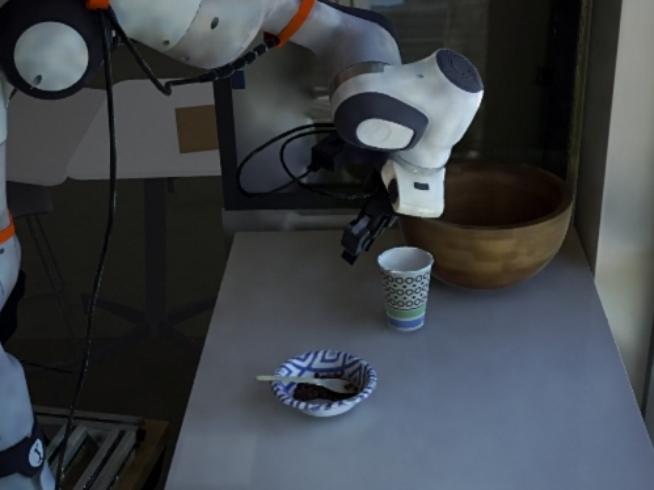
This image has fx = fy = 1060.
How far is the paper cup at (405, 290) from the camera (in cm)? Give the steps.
Actual span ~ 13.5 cm
Edges: (405, 247), (405, 331)
Apparent span = 331 - 247 = 84 px
Depth = focal length * actual span / apparent span = 1060 * 13.5 / 84 = 170.4 cm
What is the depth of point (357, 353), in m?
1.654
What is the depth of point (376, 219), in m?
1.415
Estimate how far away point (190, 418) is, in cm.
150.9
